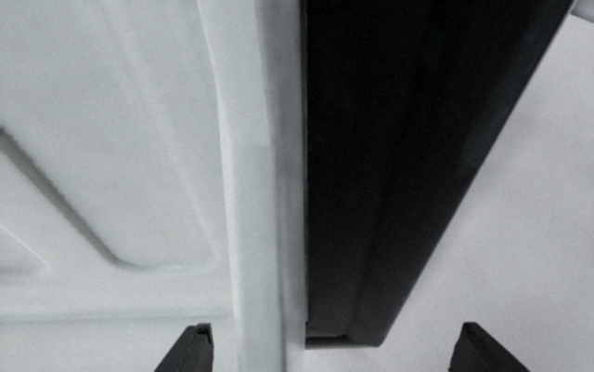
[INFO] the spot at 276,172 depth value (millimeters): 67
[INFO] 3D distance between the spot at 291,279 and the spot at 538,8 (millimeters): 57
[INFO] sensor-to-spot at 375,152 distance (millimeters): 95
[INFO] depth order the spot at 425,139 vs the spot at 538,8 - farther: spot at 425,139
